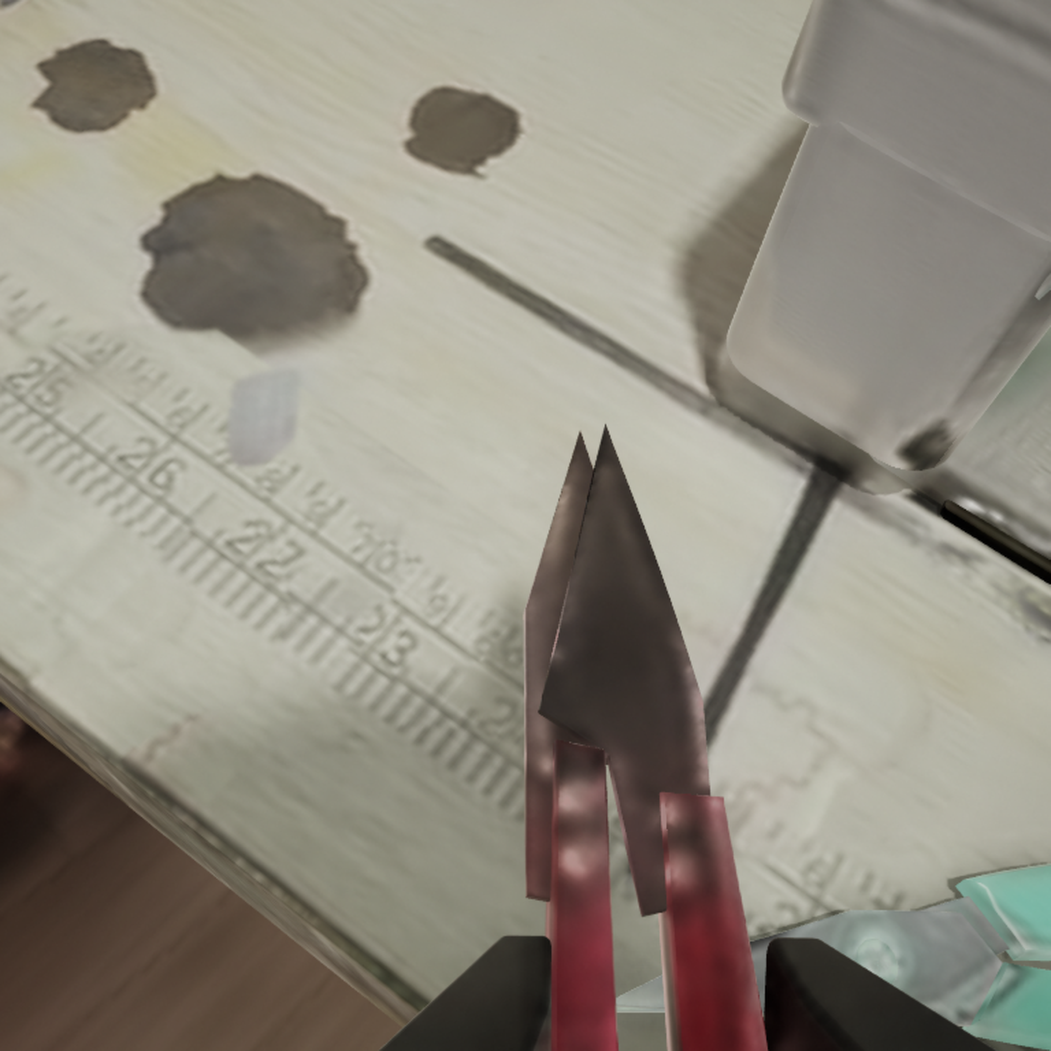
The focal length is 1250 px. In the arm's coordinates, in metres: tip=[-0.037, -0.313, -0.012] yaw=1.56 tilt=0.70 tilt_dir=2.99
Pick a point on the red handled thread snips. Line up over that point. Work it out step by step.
Red handled thread snips: at (624, 717)
Going straight down, the gripper lands: below the picture
Gap right in the picture ≈ -0.001 m
Gap up in the picture ≈ 0.024 m
Picture right, in the arm's axes = (cos(yaw), sin(yaw)) = (cos(1.56), sin(1.56)) = (0.011, 1.000)
Picture up, in the arm's axes = (-sin(yaw), cos(yaw)) = (-1.000, 0.011)
Move = gap right × picture right + gap up × picture up = -0.001 × (0.011, 1.000) + 0.024 × (-1.000, 0.011) = (-0.024, -0.001) m
Target = tip + move = (-0.037, -0.313) + (-0.024, -0.001) = (-0.061, -0.314) m
Distance to move = √((-0.024)² + (-0.001)²) = 0.024 m
Already lined up (within 0.02 m)? 0.024 ≥ 0.02, so no
